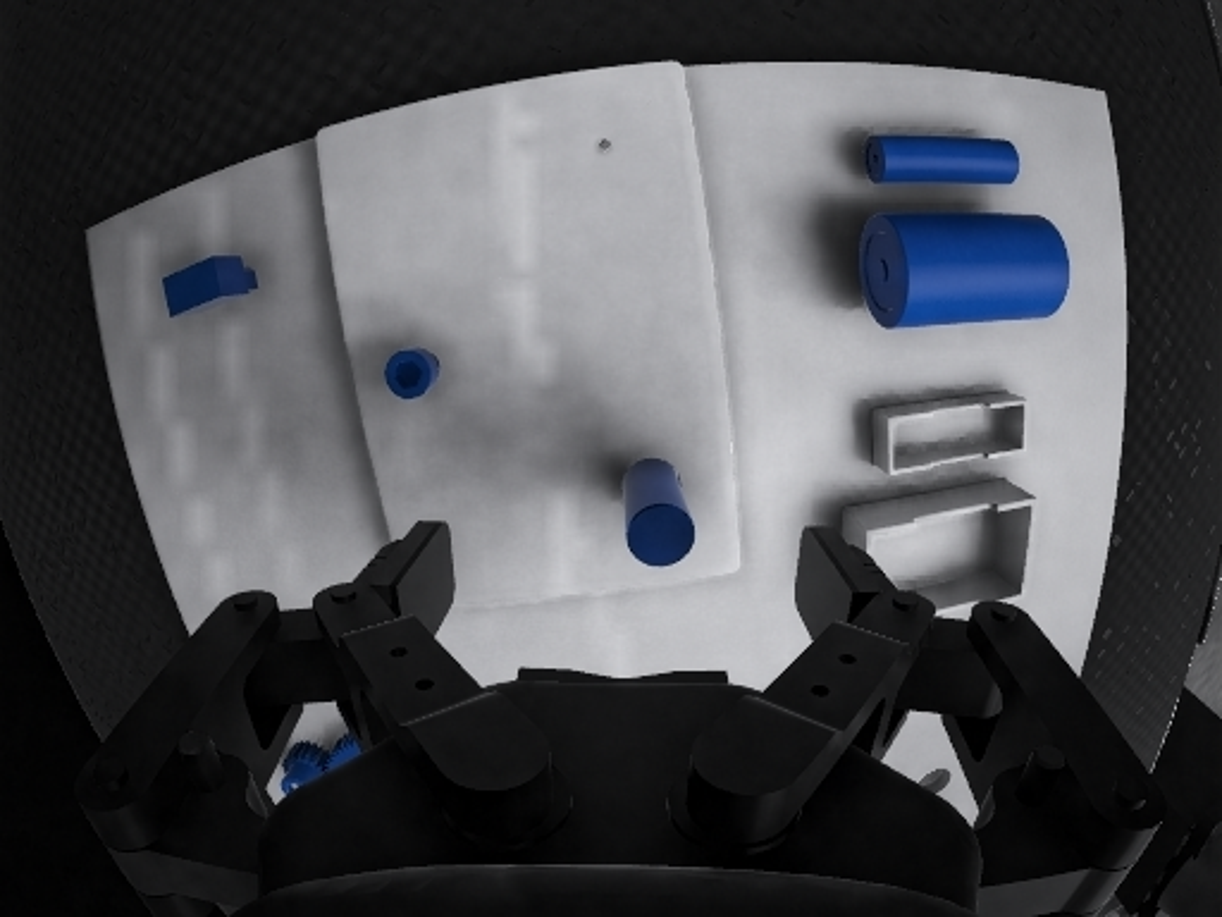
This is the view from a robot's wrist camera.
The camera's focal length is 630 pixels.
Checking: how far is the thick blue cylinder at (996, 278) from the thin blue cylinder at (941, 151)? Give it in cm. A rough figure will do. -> Just about 4 centimeters.
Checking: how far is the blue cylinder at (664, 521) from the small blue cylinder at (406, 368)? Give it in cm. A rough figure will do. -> Just about 8 centimeters.
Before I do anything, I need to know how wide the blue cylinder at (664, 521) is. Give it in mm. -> About 15 millimeters across.
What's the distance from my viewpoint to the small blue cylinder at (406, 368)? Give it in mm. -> Close to 158 millimeters.
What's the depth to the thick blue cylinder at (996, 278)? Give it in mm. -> Roughly 143 millimeters from the viewpoint.
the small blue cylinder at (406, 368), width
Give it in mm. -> It measures about 14 millimeters.
